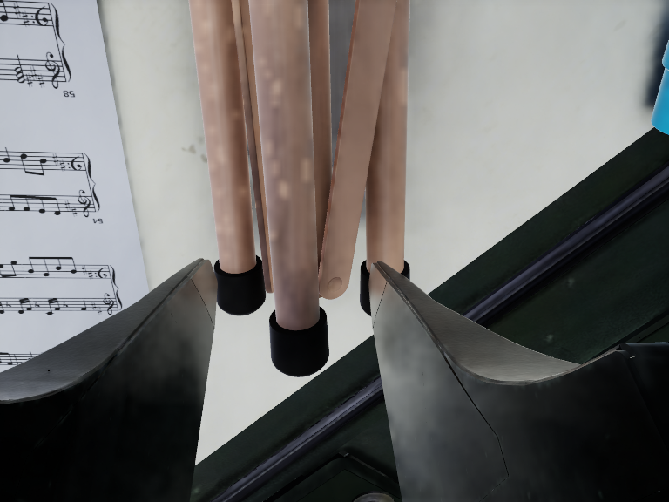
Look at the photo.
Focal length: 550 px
The camera is separated from the spot at <291, 153> by 13.2 cm.
Between the spot at <544, 91> and the pink stand at <236, 54>, the lens is nearest to the pink stand at <236, 54>.
In this image, the depth of the spot at <536, 450> is roughly 5.3 cm.
The camera sees the spot at <413, 368> at a depth of 11.1 cm.
